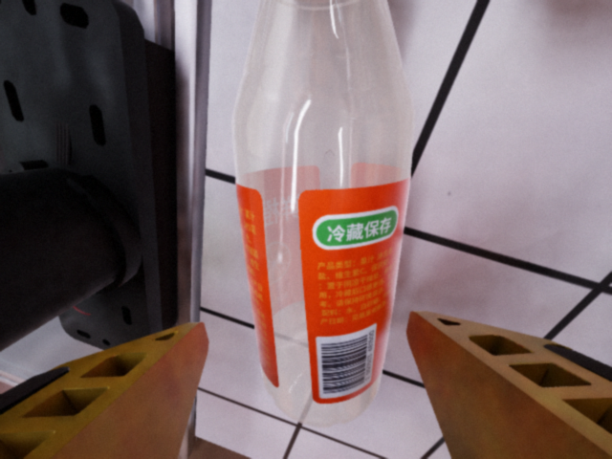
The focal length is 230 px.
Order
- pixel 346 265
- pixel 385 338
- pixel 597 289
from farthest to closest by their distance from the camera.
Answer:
pixel 597 289 → pixel 385 338 → pixel 346 265

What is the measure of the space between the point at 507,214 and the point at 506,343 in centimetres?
6.2

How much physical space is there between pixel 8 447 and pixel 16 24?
133 millimetres

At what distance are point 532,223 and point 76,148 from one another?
202 millimetres

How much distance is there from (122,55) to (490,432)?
15.5cm

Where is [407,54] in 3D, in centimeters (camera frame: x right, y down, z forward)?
(3.8, -6.5, 8.5)

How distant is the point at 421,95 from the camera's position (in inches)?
3.51

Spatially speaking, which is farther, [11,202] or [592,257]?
[592,257]

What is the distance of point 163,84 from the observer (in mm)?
103

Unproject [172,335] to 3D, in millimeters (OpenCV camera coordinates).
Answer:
(-44, 35, 75)

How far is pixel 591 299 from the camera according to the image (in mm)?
107

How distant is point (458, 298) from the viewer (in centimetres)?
12.1

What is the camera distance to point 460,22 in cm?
7.9

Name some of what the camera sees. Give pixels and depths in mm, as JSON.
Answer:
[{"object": "clear plastic bottle", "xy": [327, 281], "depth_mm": 62}]

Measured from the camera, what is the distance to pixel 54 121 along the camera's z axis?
96mm

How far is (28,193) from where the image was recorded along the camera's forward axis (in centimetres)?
8.5

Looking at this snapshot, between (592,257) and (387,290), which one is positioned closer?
(387,290)

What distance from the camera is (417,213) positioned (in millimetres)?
107
